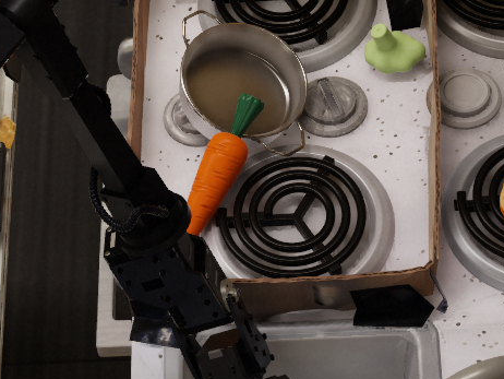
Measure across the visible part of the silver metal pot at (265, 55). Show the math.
Physical span ≈ 9.5 cm
Edge pixels: (180, 79), (307, 86)
Span in the image = sqrt((307 - 180)^2 + (86 - 79)^2) = 127 px
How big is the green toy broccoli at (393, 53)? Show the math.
Physical span ≈ 3.8 cm
Edge pixels: (368, 42), (416, 63)
Span in the image = sqrt((416 - 368)^2 + (63 - 42)^2) = 52 px
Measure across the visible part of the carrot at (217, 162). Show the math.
Physical span ≈ 2.8 cm
Edge pixels: (202, 155), (238, 173)
Span in the image = sqrt((238 - 202)^2 + (173 - 155)^2) = 40 px
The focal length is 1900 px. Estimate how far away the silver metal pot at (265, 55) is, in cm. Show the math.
Distance from the camera = focal length * physical span / span in the image = 1900 * 9.5 / 127 = 142.1 cm
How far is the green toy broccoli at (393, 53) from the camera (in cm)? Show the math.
Distance from the camera = focal length * physical span / span in the image = 1900 * 3.8 / 52 = 138.8 cm
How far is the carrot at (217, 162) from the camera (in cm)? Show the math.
Distance from the camera = focal length * physical span / span in the image = 1900 * 2.8 / 40 = 133.0 cm
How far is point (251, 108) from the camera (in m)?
1.331
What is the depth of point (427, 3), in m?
1.402
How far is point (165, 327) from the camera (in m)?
1.305
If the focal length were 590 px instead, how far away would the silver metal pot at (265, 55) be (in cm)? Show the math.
Distance from the camera = focal length * physical span / span in the image = 590 * 9.5 / 127 = 44.1 cm
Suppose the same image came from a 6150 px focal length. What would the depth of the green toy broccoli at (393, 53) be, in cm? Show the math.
Distance from the camera = focal length * physical span / span in the image = 6150 * 3.8 / 52 = 449.4 cm
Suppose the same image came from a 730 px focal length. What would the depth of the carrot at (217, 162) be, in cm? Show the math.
Distance from the camera = focal length * physical span / span in the image = 730 * 2.8 / 40 = 51.1 cm
